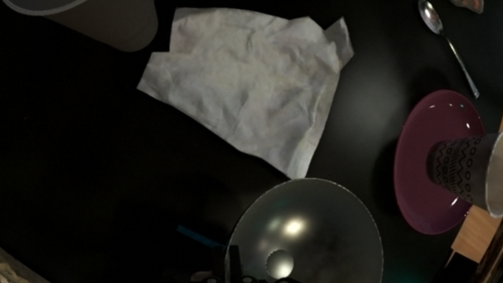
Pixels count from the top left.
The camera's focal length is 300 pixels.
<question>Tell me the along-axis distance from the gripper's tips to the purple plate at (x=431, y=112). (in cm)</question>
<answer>14.0cm</answer>
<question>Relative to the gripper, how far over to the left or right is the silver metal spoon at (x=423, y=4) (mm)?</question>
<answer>right: 275mm</answer>
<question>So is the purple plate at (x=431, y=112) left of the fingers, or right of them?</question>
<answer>right</answer>
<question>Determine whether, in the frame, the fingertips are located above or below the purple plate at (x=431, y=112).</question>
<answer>below</answer>
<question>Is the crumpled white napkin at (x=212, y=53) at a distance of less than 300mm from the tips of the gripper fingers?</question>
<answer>yes</answer>
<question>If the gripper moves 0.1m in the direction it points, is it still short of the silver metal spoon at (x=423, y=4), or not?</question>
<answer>yes</answer>
